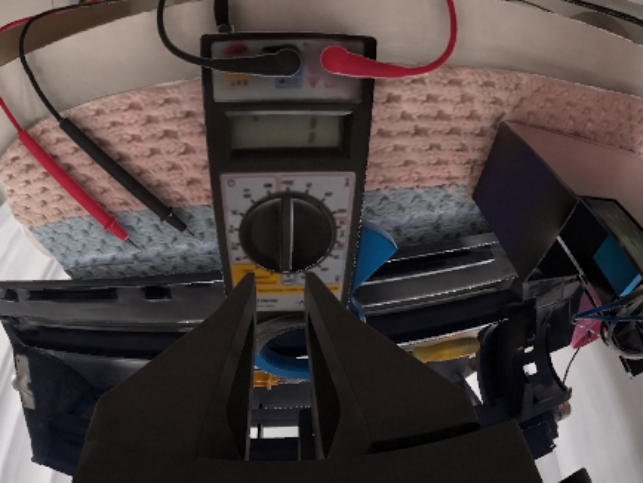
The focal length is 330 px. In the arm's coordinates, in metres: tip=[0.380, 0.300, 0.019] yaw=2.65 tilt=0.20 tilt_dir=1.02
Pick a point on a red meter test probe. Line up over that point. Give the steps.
Red meter test probe: pixel (55, 168)
Spot straight below the gripper: (280, 223)
Offset right in the image ≈ -0.135 m
Offset up in the image ≈ 0.009 m
Image right, in the arm's axes = (cos(yaw), sin(yaw)) = (cos(2.65), sin(2.65)) = (-0.882, 0.472)
Image up, in the arm's axes = (-sin(yaw), cos(yaw)) = (-0.472, -0.882)
Move = offset right × image right + offset up × image up = -0.135 × (-0.882, 0.472) + 0.009 × (-0.472, -0.882) = (0.115, -0.072) m
Target = tip + move = (0.380, 0.300) + (0.115, -0.072) = (0.495, 0.228) m
Distance to move = √(0.115² + (-0.072)²) = 0.136 m
Lined up to begin with (within 0.02 m)? 0.136 ≥ 0.02, so no
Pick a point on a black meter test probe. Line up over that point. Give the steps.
Black meter test probe: pixel (148, 200)
Spot straight below the gripper: (280, 223)
Offset right in the image ≈ -0.074 m
Offset up in the image ≈ -0.014 m, after correcting for the viewing angle (in raw pixels, the point is above the landing spot)
Image right, in the arm's axes = (cos(yaw), sin(yaw)) = (cos(2.65), sin(2.65)) = (-0.882, 0.472)
Image up, in the arm's axes = (-sin(yaw), cos(yaw)) = (-0.472, -0.882)
Move = offset right × image right + offset up × image up = -0.074 × (-0.882, 0.472) + (-0.014) × (-0.472, -0.882) = (0.072, -0.023) m
Target = tip + move = (0.380, 0.300) + (0.072, -0.023) = (0.452, 0.277) m
Distance to move = √(0.072² + (-0.023)²) = 0.076 m
Lined up to begin with (within 0.02 m)? 0.076 ≥ 0.02, so no
